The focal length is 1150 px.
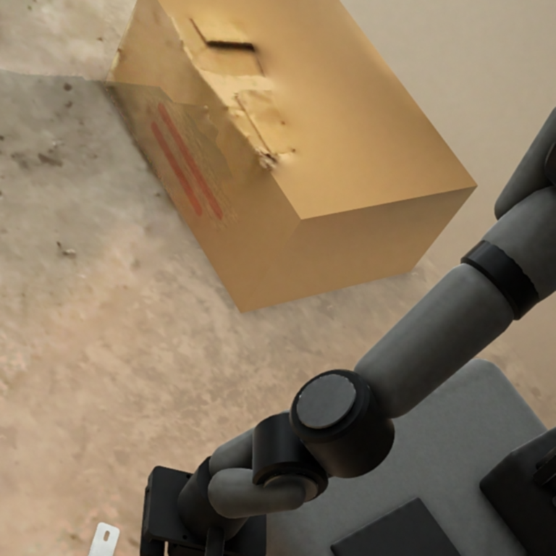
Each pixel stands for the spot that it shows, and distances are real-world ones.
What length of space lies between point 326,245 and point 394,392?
85.3 centimetres

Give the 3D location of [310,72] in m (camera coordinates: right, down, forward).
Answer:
(0.051, -0.320, 1.787)

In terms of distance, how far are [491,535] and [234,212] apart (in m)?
0.599

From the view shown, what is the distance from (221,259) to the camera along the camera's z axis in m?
1.732

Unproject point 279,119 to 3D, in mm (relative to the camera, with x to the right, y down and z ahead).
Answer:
(3, -233, 1683)

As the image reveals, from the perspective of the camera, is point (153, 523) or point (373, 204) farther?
point (373, 204)

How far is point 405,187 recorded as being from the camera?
1703 mm

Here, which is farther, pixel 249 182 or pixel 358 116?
pixel 358 116

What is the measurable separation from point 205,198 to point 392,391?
3.105 ft

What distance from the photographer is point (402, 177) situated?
171.6 cm

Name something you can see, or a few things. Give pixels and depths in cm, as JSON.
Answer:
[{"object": "carton", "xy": [287, 194], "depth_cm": 158.6}, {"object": "silver metal ruler", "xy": [97, 549], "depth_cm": 138.3}]

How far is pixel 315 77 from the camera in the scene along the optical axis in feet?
5.850

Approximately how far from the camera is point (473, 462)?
1444 millimetres

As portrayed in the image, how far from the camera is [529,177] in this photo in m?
0.868

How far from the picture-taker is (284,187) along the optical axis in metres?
1.591

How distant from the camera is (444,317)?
2.745 feet

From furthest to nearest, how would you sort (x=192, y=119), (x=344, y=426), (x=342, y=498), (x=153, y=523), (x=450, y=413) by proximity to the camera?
(x=192, y=119) → (x=450, y=413) → (x=342, y=498) → (x=153, y=523) → (x=344, y=426)

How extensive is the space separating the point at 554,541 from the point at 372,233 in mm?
564
